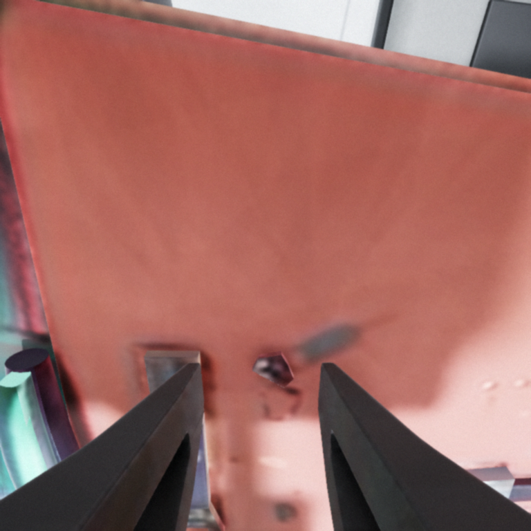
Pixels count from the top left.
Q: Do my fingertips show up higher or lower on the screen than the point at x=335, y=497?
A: higher
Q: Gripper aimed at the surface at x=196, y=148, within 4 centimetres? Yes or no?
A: no
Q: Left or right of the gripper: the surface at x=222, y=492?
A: left
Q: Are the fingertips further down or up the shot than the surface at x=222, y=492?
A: up
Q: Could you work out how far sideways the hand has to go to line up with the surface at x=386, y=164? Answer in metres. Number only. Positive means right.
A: 0.027
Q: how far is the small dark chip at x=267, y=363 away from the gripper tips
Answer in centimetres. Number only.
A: 1.0
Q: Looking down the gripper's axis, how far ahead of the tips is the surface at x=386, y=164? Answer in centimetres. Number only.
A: 1.2
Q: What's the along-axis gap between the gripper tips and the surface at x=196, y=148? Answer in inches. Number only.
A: 0.5
